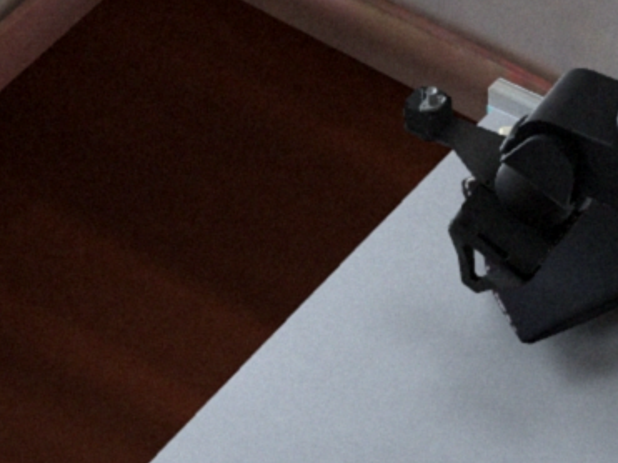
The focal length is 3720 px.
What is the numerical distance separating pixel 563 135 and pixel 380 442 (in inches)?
14.87

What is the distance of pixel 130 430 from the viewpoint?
3663 millimetres

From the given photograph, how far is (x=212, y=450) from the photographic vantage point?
2706 millimetres

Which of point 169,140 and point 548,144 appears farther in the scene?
point 169,140

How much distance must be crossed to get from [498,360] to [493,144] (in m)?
0.281

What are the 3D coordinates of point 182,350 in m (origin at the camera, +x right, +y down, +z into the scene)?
(-0.127, 0.120, 3.733)

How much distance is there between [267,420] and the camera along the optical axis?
2.725m

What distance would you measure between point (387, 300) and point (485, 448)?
6.31 inches

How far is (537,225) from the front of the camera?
8.225 ft

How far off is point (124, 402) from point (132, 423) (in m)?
0.029

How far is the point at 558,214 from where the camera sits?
249.8 centimetres

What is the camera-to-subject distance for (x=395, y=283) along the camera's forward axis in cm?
281.5

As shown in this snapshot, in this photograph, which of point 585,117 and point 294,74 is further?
point 294,74

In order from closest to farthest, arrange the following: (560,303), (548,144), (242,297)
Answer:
1. (548,144)
2. (560,303)
3. (242,297)

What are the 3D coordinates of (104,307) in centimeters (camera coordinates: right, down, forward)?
(-20.8, 7.7, 377.3)

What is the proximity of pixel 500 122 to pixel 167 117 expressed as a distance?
1068mm

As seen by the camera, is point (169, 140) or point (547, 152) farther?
point (169, 140)

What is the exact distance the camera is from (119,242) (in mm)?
3833

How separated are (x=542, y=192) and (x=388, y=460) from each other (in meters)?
0.312

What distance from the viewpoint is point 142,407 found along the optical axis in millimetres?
3683

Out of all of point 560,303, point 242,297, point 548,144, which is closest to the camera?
point 548,144

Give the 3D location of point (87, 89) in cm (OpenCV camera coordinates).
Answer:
(-23.7, -15.2, 398.3)

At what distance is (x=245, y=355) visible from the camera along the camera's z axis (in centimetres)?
372.9
